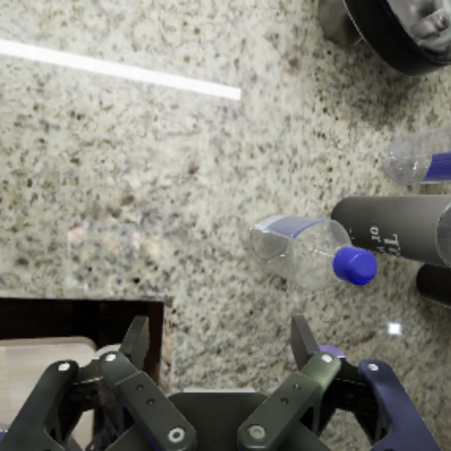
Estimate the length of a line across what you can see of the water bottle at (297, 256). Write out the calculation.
Physical span ≈ 7.0 cm
Endpoints: (295, 284), (301, 217)
Span in pixels = √((301 - 295)² + (284 - 217)²) = 67 px
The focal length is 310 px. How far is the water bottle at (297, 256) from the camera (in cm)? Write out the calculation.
Depth = focal length · physical span / span in pixels = 310 · 7.0 / 67 = 32.4 cm
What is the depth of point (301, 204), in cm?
42.7
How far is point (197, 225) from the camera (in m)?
0.389
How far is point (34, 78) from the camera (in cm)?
32.6
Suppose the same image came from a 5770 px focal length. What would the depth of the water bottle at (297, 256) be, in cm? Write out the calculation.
Depth = focal length · physical span / span in pixels = 5770 · 7.0 / 67 = 602.8 cm
